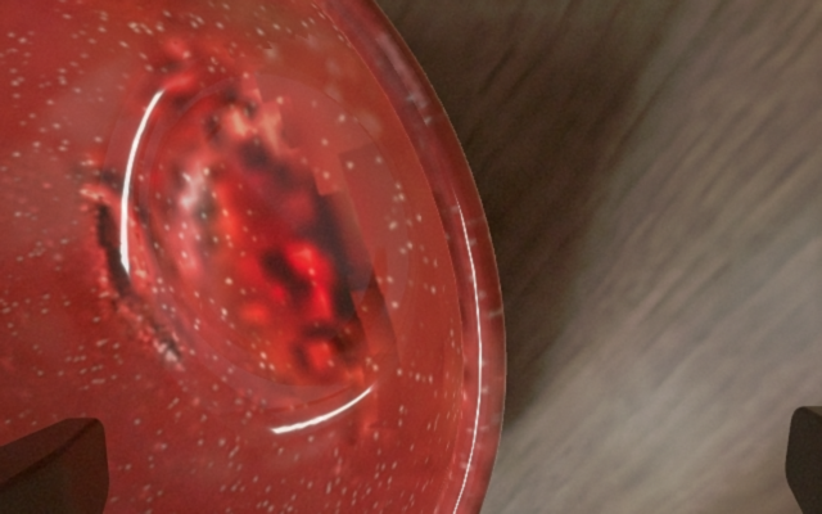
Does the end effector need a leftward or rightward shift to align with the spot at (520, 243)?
right
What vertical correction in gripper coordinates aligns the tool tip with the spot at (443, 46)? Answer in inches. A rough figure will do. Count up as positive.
+2
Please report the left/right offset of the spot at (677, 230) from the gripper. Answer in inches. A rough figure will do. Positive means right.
+2
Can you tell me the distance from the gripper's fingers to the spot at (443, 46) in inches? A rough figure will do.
4
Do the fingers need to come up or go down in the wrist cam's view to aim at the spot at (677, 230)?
up
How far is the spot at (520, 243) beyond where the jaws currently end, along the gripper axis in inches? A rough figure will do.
3
